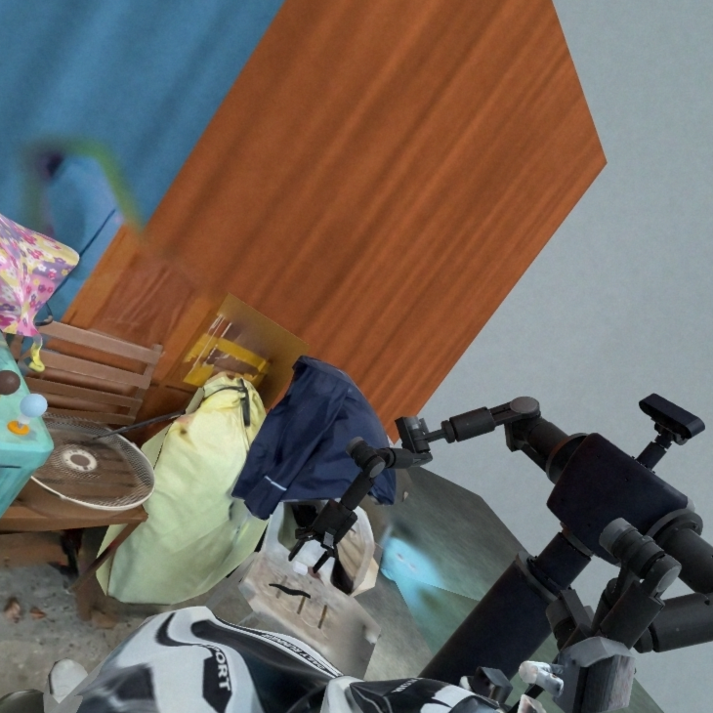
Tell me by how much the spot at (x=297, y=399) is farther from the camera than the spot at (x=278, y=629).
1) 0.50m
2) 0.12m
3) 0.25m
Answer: 1)
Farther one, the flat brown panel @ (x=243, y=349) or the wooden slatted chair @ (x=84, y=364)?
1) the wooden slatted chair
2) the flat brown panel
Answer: 2)
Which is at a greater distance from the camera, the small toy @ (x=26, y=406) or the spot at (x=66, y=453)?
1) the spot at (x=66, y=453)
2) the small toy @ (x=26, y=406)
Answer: 1)
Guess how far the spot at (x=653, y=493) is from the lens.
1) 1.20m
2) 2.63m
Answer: 1)
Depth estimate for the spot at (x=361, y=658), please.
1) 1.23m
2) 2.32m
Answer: 1)
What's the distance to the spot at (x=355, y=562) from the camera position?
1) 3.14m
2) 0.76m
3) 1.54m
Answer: 3)
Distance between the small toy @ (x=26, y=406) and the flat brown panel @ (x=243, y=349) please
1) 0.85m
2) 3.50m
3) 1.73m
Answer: 1)
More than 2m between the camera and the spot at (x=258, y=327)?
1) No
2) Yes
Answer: 1)
